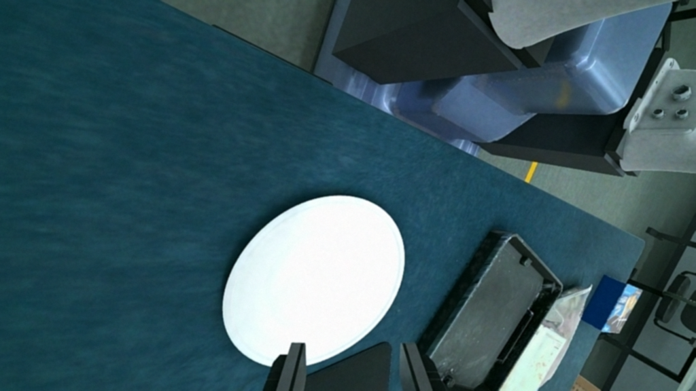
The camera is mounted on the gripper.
estimated depth of the point at (474, 237) = 43.3 centimeters.
the white plate at (344, 267) camera range = 32.6 centimeters.
further back: the blue snack box at (603, 313) or the point at (533, 274) = The blue snack box at (603, 313).
